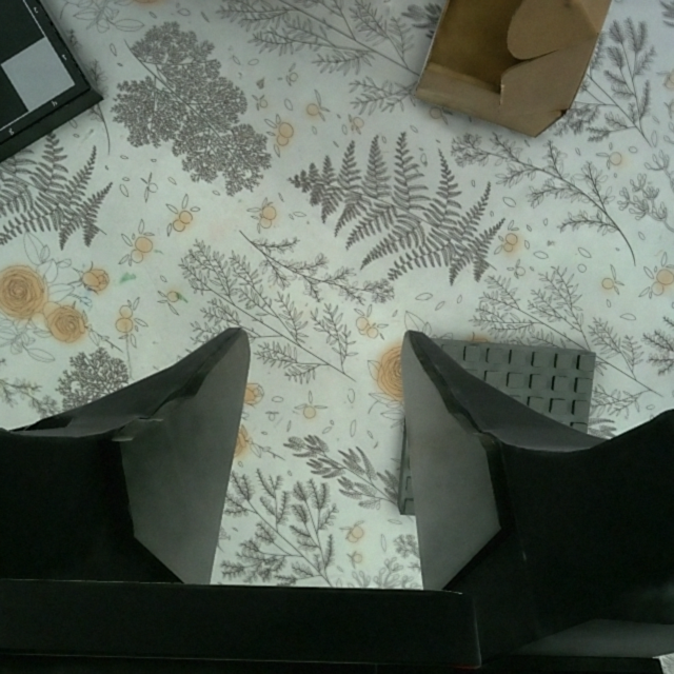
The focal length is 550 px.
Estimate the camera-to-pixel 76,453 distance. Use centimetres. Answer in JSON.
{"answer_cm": 6.3}
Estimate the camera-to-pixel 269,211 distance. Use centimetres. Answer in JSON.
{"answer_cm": 40.4}
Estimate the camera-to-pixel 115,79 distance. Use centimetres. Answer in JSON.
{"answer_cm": 39.7}
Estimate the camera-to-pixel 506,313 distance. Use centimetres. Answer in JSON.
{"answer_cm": 40.9}
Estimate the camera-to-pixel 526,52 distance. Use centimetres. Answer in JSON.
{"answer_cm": 27.4}
